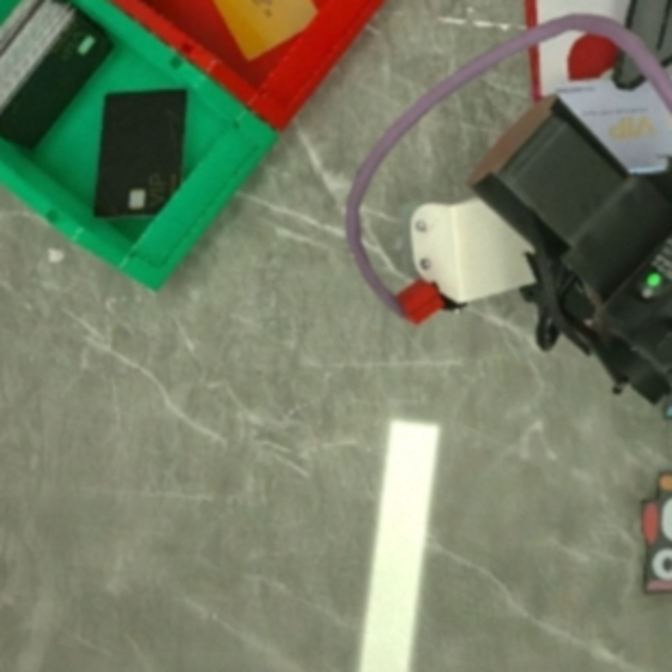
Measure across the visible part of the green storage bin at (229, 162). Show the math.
True size: about 12.0 cm
Opposite edges: (20, 199), (152, 34)
Size in the image = sqrt((152 - 20)^2 + (199 - 34)^2) = 211 px
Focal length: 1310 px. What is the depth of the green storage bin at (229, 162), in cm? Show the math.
Distance from the camera = focal length * true size / size in the image = 1310 * 12.0 / 211 = 74.5 cm
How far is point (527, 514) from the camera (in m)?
0.772
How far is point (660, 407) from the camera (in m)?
0.775
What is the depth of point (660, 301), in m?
0.513
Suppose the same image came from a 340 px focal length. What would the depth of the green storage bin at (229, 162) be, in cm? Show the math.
Distance from the camera = focal length * true size / size in the image = 340 * 12.0 / 211 = 19.3 cm
